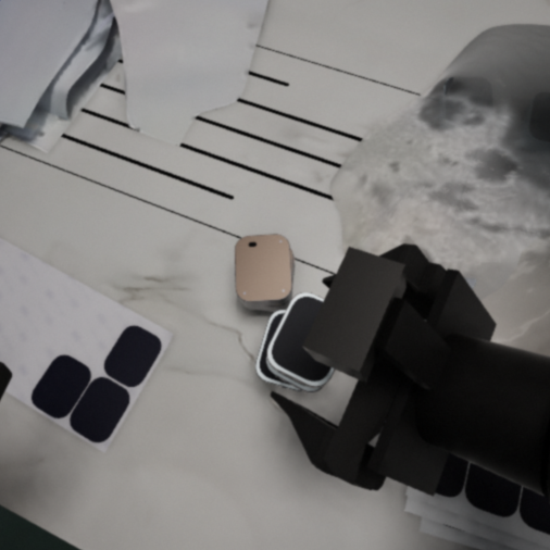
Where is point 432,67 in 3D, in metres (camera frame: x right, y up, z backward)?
(0.170, 0.225, -0.484)

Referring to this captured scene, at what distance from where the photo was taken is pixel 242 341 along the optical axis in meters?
0.412

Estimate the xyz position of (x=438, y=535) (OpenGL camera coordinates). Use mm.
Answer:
(131, -208, -357)

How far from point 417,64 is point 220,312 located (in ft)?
1.124

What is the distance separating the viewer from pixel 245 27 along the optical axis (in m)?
0.502

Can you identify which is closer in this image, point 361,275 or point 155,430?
point 361,275

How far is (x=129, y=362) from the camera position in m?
0.409

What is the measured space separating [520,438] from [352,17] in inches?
19.30

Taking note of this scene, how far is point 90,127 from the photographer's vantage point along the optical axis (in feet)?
1.605

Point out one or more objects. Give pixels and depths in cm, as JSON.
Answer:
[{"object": "white backing sheet", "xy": [26, 304], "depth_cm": 43.2}, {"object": "pad sheet", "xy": [486, 529], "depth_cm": 35.4}]

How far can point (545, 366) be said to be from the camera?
0.603ft

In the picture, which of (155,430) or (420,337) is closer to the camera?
(420,337)

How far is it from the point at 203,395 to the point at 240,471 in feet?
0.235

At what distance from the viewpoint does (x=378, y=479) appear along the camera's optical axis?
253mm

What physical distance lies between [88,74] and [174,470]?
43.4 centimetres

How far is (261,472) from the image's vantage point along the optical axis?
379mm

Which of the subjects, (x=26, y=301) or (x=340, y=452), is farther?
(x=26, y=301)

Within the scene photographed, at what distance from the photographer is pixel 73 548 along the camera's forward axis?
1042 millimetres
